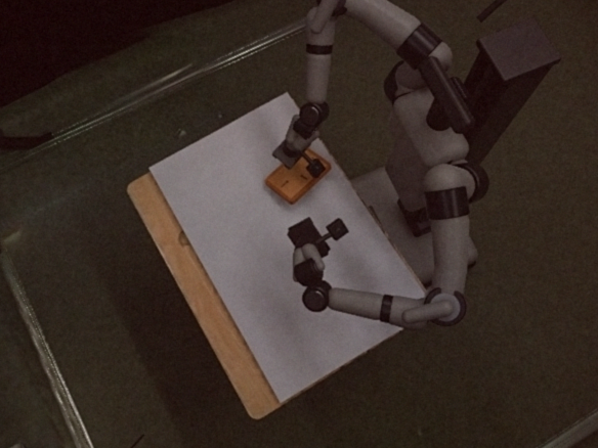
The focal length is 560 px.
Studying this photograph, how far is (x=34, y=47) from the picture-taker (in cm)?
217.5

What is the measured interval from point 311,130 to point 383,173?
0.762 metres

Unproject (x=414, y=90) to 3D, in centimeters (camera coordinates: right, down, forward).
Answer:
(27.5, -32.0, 135.2)

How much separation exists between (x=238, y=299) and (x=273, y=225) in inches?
9.48

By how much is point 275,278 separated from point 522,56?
0.847m

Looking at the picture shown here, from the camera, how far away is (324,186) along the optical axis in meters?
1.679

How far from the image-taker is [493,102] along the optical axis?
121.9 cm

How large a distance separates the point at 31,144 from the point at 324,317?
1565mm

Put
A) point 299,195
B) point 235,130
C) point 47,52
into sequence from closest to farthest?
point 299,195
point 235,130
point 47,52

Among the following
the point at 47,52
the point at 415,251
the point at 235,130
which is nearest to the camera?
the point at 235,130

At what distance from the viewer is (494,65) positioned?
1.113 meters

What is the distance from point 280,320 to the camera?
1559 millimetres

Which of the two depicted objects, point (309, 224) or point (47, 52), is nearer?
point (309, 224)

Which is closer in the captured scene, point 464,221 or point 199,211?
point 464,221

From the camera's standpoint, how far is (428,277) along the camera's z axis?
2.045 meters

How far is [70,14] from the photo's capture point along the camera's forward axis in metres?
2.136

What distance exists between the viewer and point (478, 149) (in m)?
1.464

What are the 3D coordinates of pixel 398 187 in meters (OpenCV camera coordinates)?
(0.288, -0.105, 1.630)

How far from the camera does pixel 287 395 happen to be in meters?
1.498

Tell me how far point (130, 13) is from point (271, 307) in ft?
5.003

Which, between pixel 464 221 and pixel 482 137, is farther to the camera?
pixel 482 137

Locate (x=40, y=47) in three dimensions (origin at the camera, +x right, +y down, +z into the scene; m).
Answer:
(-1.041, -0.712, 2.199)

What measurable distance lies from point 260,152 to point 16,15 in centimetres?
109.9
